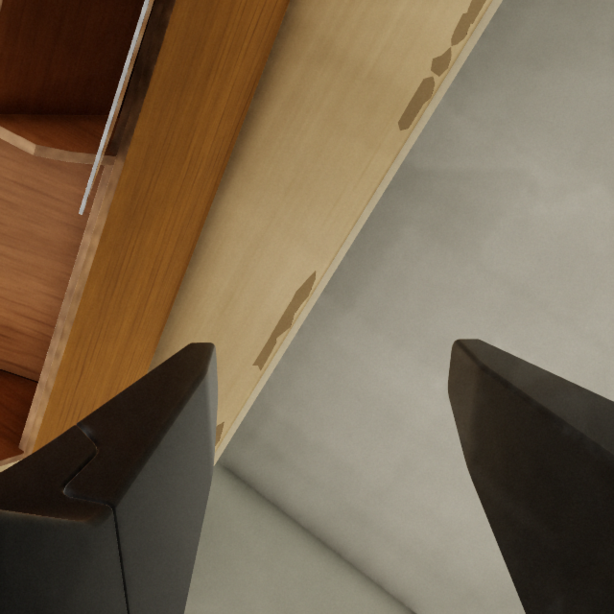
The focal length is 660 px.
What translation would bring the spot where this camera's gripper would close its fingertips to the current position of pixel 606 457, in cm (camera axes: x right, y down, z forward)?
(2.6, 0.4, -4.4)

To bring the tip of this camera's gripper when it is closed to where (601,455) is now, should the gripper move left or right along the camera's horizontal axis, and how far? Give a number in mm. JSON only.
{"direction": "right", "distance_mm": 26}

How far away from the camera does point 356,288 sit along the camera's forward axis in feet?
1.13

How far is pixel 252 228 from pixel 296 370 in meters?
0.17

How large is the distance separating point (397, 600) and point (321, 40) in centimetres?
32.0

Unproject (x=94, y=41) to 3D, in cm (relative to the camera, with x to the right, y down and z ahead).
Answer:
(-5.2, -6.5, 16.2)

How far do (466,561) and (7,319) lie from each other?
0.28m

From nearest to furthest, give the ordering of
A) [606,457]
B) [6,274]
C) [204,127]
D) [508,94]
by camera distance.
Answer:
[606,457], [204,127], [6,274], [508,94]

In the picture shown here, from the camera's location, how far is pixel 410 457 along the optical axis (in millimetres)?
360

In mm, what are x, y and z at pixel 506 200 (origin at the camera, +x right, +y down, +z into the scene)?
(93, -49, 309)

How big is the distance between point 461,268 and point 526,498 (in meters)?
0.25

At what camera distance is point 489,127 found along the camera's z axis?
0.30m

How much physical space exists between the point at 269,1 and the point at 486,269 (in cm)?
18.4

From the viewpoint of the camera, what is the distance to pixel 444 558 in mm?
369

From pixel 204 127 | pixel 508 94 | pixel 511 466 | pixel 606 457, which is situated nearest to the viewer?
pixel 606 457

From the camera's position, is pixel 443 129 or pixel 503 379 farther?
pixel 443 129

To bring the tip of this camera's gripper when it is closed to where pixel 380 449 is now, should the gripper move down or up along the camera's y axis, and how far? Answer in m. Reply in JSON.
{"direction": "down", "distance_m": 0.068}

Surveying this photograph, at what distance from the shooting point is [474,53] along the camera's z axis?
0.30 m

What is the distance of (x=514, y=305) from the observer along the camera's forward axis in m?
0.32

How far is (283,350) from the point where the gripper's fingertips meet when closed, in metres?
0.12

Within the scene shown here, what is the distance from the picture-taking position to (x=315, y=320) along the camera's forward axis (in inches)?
14.12

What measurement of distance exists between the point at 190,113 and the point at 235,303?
7.0cm

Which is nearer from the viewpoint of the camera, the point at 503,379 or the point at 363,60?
the point at 503,379

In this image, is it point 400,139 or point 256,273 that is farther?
point 256,273

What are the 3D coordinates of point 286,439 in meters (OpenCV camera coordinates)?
(-0.012, 0.077, 0.385)

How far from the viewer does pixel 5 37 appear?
5.39 inches

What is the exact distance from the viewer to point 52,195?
19.3 cm
